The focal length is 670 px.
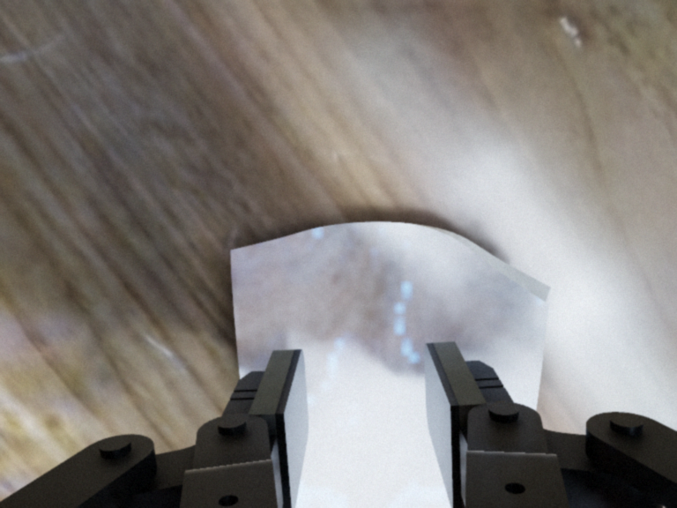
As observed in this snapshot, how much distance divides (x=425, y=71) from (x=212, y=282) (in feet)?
0.260

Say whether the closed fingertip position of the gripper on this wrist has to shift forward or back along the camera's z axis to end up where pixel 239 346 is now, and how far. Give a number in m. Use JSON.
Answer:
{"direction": "forward", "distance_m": 0.022}

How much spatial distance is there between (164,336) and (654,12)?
15.3 cm

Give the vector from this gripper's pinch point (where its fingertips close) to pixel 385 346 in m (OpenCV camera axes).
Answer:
(0.006, -0.008, 0.024)

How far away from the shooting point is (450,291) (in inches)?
6.59

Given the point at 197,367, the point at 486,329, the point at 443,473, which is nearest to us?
the point at 443,473

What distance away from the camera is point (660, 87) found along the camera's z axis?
0.169 m

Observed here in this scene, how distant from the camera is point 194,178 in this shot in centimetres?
17.7

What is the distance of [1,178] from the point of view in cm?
17.8

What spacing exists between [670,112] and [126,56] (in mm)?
139

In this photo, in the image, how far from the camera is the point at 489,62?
0.554ft

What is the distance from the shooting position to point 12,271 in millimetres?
183

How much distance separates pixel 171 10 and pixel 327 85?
0.043 metres

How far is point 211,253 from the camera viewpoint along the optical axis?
0.593 feet

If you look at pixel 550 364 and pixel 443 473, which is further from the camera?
pixel 550 364

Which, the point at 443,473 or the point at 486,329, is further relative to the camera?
the point at 486,329

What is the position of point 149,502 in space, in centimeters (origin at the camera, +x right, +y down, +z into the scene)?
(-3.0, 3.9, 10.6)

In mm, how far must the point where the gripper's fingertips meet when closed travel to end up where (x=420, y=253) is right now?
38

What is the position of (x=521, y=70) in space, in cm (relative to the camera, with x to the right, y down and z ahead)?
(4.6, -4.6, 16.9)

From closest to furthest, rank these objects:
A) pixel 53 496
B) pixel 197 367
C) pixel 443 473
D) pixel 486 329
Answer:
pixel 53 496 → pixel 443 473 → pixel 486 329 → pixel 197 367

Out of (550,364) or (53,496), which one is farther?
(550,364)

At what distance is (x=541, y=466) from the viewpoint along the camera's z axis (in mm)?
87

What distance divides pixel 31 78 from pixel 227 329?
83 mm

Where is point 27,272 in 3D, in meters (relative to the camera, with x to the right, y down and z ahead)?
(-0.085, 0.005, 0.183)

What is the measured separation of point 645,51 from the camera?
0.167m

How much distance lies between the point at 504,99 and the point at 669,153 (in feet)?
0.148

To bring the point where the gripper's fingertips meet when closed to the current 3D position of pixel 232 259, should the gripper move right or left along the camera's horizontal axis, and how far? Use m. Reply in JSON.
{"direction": "left", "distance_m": 0.032}
